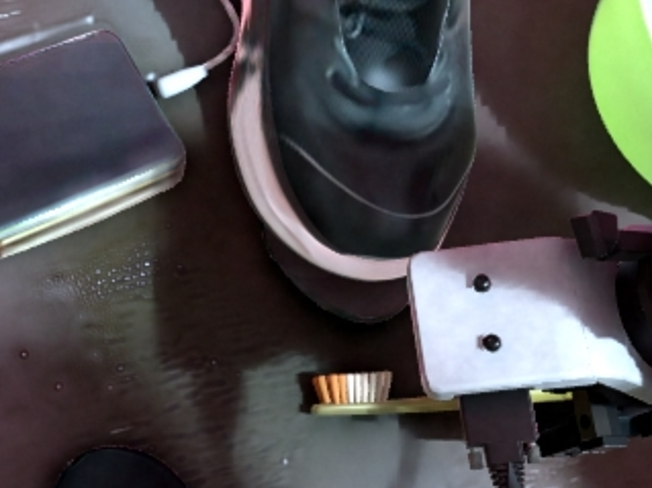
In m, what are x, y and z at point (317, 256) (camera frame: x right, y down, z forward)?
(-0.003, 0.005, 0.431)

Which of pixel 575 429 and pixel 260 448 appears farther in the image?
pixel 260 448

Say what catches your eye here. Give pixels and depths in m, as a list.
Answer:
- yellow toothbrush (373, 388): 0.444 m

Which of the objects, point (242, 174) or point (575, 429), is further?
point (242, 174)

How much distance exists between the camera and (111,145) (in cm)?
44.5

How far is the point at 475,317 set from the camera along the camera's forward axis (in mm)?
345

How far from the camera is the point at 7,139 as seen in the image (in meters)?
0.428

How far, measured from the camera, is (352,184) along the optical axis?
41.9cm

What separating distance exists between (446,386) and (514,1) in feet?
0.991

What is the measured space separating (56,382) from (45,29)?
6.32 inches

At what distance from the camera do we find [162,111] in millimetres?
472

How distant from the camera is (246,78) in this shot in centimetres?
46.4

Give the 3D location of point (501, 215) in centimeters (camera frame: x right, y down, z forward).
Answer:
(8.5, -1.4, 52.0)

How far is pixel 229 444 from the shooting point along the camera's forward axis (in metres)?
0.429

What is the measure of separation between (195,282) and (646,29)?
22.7cm

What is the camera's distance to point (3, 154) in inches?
16.75

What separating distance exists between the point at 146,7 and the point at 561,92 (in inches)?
8.77

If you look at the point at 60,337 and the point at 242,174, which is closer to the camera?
the point at 60,337
